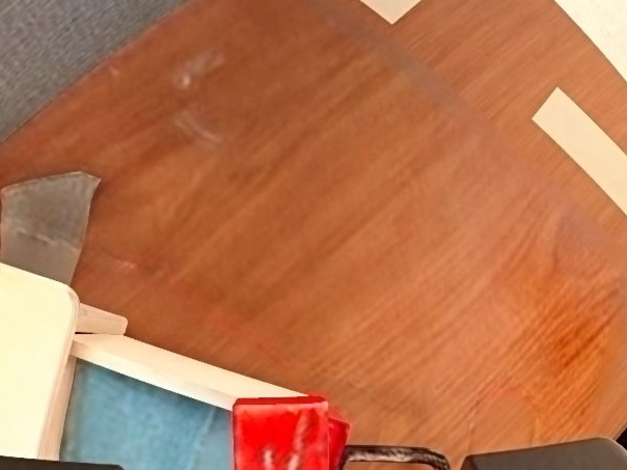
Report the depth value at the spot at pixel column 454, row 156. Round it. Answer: Approximately 30 centimeters.
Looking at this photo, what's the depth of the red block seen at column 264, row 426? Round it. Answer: Close to 14 centimeters.
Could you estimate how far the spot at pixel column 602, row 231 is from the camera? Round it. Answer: Estimated at 30 centimeters.
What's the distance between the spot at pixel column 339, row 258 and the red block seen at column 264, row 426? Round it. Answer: Looks like 15 centimeters.
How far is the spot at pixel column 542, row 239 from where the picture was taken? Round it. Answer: Maybe 29 centimeters.
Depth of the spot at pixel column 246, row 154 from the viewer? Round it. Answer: About 29 centimeters.
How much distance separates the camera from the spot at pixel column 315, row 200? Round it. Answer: Roughly 28 centimeters.
